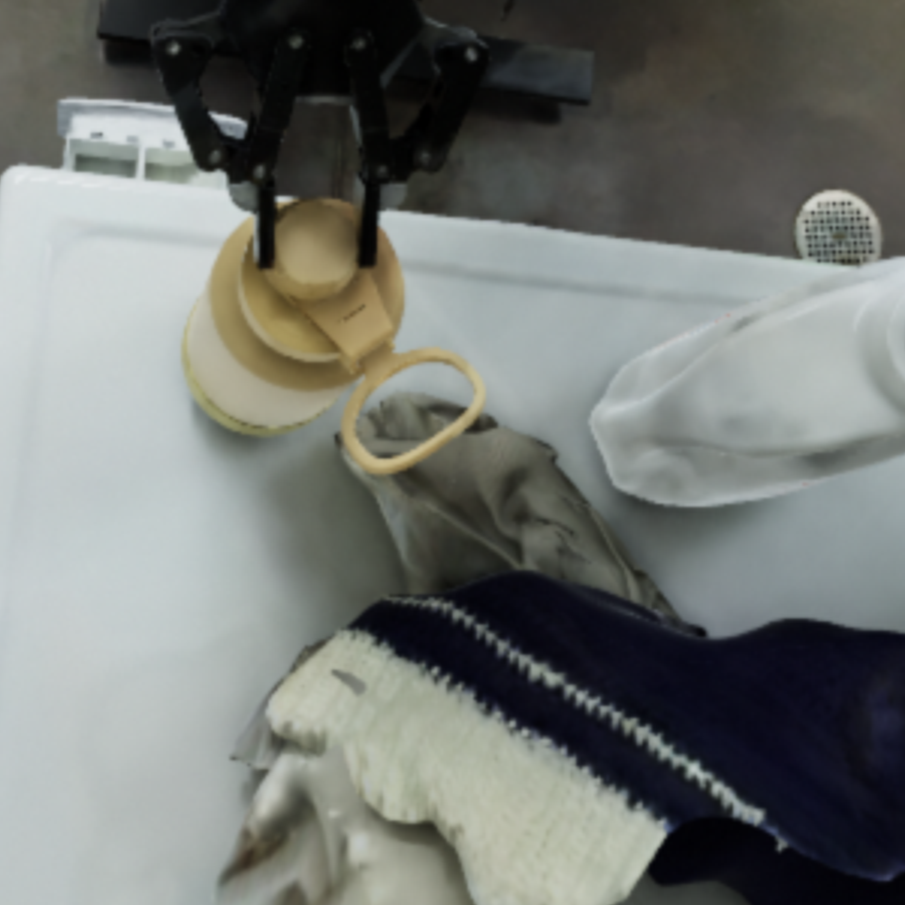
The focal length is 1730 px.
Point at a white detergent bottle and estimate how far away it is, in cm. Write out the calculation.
Position in the image: (734, 387)
Endpoints: (759, 298), (820, 481)
Span in pixels = sqrt((820 - 759)^2 + (481 - 298)^2) = 193 px
Actual span: about 9.7 cm
Depth = focal length * actual span / span in pixels = 1730 * 9.7 / 193 = 86.9 cm
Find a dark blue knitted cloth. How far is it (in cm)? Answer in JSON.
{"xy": [876, 800], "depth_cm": 89.5}
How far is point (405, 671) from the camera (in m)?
0.88
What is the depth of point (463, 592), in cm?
89.8
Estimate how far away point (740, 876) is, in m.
0.95
